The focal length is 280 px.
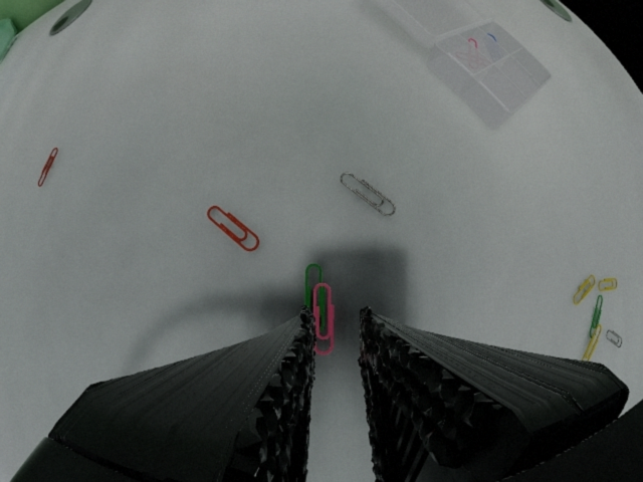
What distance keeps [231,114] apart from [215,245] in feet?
0.215

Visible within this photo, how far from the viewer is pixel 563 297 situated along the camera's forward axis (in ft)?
0.371

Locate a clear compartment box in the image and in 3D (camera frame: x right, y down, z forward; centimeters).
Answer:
(499, 79), at (10.3, -9.3, 12.2)

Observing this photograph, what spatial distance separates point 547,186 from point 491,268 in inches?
2.70

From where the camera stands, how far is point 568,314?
11.1cm

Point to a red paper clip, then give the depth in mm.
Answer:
[221, 225], 113 mm

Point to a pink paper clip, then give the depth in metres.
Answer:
[322,337], 0.103 metres

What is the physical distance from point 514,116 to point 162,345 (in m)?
0.226

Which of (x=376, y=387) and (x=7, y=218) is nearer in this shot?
(x=376, y=387)

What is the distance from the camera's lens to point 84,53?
139mm

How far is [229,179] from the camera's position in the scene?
0.391 ft

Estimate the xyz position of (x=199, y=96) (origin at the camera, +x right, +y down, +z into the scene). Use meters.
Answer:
(-0.065, -0.077, 0.128)

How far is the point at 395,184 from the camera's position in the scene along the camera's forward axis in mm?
121

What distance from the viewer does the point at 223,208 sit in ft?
0.382

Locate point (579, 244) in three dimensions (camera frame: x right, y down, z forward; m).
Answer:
(0.154, 0.002, 0.119)

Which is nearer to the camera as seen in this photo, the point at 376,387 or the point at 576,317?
the point at 376,387

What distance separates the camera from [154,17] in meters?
0.145

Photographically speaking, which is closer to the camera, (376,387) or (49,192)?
(376,387)

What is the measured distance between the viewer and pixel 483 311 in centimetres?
11.1

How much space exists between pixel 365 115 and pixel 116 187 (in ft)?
0.433
